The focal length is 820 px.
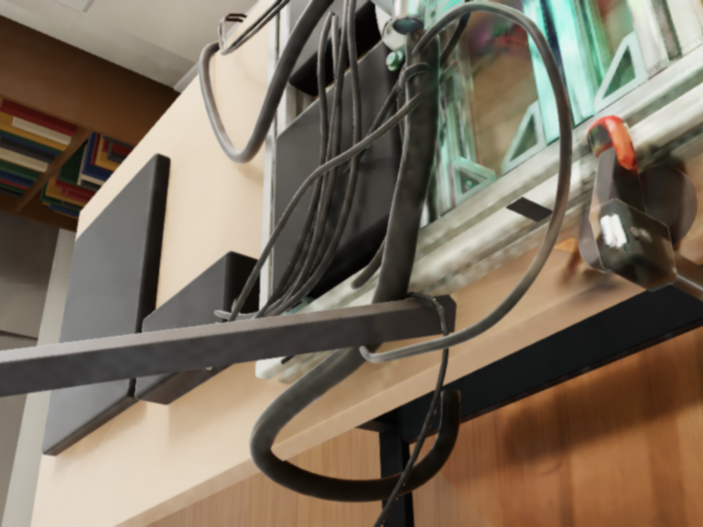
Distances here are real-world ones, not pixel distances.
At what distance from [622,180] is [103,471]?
822 mm

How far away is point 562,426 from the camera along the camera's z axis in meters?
1.394

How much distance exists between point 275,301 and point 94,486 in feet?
1.672

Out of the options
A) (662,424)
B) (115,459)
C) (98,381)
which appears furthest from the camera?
(662,424)

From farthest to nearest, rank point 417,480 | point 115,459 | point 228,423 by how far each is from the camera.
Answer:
point 115,459
point 417,480
point 228,423

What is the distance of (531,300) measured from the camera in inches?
20.86

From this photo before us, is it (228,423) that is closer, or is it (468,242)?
(468,242)

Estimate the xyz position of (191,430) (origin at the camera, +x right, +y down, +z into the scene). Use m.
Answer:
(-0.169, 0.177, 0.875)

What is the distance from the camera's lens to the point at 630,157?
1.395 feet

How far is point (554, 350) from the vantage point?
131.5cm

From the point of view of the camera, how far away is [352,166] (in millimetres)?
638

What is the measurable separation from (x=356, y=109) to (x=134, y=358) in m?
0.269

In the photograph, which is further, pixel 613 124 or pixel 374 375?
pixel 374 375

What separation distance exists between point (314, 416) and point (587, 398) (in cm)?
80.5

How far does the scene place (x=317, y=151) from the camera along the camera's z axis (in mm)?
715

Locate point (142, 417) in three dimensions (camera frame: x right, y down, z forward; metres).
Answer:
(-0.250, 0.185, 0.991)

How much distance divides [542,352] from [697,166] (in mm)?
911

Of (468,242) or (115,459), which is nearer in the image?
(468,242)

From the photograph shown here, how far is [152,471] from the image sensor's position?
92.5cm

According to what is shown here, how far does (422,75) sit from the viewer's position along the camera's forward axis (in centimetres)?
54.1

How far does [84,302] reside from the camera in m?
1.224

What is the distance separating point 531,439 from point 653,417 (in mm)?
252

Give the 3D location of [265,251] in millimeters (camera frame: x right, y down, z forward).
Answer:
(-68, -10, 654)
